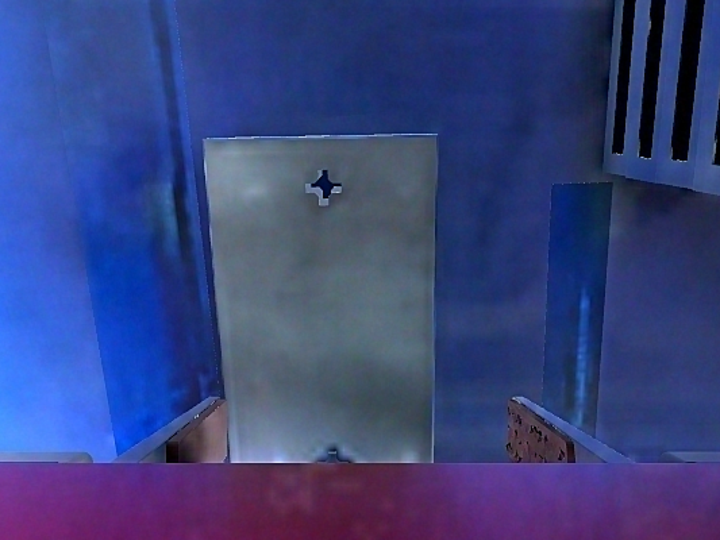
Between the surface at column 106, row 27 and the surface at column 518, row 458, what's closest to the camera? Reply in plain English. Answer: The closer one is the surface at column 518, row 458.
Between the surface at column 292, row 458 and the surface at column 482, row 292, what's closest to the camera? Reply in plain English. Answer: The closer one is the surface at column 292, row 458.
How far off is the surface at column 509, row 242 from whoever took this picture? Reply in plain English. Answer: Close to 28.6 centimetres.
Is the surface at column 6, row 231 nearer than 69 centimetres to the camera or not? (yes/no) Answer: Yes.
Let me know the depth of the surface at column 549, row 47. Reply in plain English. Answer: The surface at column 549, row 47 sits about 26.4 centimetres away.
